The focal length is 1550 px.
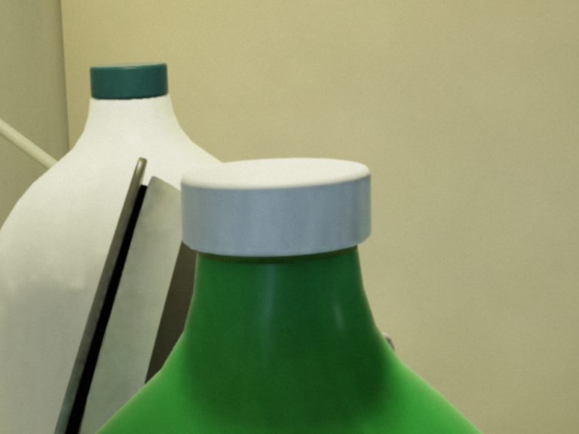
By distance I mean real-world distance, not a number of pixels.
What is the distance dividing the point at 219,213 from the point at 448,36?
0.87 m

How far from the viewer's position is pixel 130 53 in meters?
1.17

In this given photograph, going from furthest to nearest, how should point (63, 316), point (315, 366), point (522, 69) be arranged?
point (522, 69), point (63, 316), point (315, 366)

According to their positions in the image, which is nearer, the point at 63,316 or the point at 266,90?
the point at 63,316

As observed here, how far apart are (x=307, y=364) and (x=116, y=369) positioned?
205 mm

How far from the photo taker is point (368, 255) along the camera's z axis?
117.0 cm

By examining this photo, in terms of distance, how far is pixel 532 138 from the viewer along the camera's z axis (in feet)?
3.75

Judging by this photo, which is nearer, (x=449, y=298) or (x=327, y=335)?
(x=327, y=335)

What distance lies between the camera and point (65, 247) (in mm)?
707

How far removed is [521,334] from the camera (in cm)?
116.8

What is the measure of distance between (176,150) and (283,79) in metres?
0.42

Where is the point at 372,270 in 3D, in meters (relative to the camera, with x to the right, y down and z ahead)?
(0.062, 0.041, 1.172)

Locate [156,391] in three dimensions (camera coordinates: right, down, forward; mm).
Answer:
(-26, 34, 305)

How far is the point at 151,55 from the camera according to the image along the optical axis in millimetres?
1164

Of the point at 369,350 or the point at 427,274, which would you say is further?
the point at 427,274

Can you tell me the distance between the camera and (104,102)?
2.441 feet

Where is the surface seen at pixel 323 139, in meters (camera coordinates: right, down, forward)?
(0.026, -0.058, 1.160)

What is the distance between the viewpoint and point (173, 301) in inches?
19.56

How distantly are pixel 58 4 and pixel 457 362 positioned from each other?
40.2 centimetres

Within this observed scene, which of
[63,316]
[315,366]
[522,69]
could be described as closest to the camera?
[315,366]

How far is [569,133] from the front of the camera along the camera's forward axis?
1141mm

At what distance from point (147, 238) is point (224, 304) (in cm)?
20.8

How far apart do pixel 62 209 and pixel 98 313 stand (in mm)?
236
